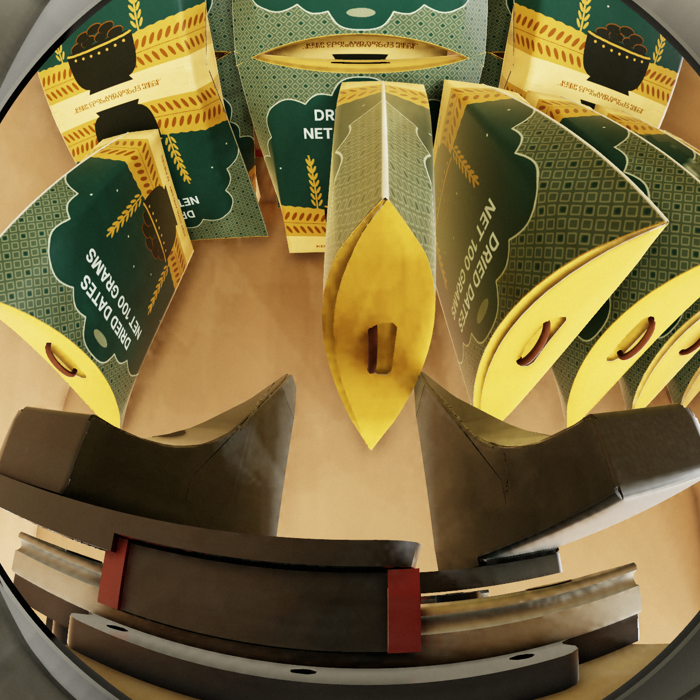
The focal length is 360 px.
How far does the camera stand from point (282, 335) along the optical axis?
23.1 cm

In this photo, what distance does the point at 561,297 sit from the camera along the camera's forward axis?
9.6 cm

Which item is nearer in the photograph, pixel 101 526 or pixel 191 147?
pixel 101 526

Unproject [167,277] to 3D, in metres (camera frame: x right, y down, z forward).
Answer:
(-0.122, -0.048, 0.215)

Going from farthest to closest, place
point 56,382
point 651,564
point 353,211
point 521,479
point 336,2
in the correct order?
point 56,382 → point 651,564 → point 336,2 → point 353,211 → point 521,479

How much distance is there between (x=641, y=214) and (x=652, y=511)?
206mm

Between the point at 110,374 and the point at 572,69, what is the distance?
0.301 meters

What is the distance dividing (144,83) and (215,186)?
0.087 metres

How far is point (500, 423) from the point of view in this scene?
8.3 centimetres

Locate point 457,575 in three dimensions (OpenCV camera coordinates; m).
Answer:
(0.023, 0.049, 0.064)

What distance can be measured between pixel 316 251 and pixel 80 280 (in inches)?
6.63

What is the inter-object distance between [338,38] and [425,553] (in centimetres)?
29.1

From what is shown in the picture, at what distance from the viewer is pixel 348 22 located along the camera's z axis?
0.124 m

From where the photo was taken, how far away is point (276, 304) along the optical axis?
0.244 m

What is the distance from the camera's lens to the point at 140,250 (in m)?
0.174

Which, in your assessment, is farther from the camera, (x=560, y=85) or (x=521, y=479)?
(x=560, y=85)

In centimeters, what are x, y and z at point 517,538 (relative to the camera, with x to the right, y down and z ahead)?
(2.8, 3.1, 4.9)

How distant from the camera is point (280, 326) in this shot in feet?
0.769

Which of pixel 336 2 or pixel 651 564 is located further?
pixel 651 564

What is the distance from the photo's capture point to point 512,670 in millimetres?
18

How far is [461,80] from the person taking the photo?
0.511ft

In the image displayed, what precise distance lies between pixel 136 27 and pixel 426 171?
179mm

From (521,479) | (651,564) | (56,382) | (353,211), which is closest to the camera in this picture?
(521,479)
